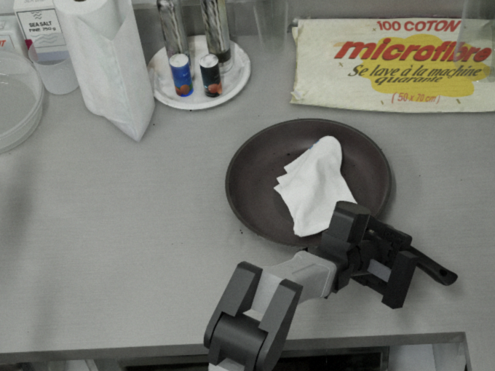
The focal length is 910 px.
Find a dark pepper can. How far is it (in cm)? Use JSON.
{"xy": [207, 77], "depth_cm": 190.2}
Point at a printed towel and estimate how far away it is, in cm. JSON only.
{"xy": [369, 63], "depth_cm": 196.4}
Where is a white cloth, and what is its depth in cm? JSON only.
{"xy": [319, 197], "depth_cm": 170.9}
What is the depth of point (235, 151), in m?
1.85
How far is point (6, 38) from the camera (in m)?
1.96
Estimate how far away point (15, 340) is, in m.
1.62
